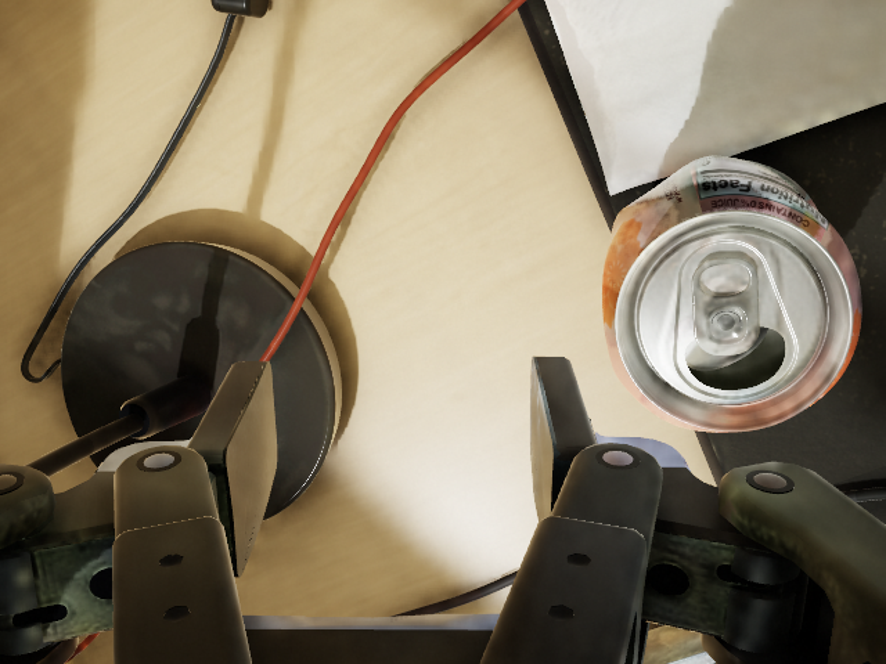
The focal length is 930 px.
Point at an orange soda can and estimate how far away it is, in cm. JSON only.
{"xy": [710, 246], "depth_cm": 22.1}
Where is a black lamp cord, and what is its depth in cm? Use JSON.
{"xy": [67, 288], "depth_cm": 39.4}
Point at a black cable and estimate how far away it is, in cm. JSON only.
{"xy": [474, 595], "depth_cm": 38.5}
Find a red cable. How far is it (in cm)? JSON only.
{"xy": [350, 194], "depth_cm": 34.3}
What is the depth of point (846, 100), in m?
0.299
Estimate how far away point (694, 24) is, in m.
0.312
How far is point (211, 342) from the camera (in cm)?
37.1
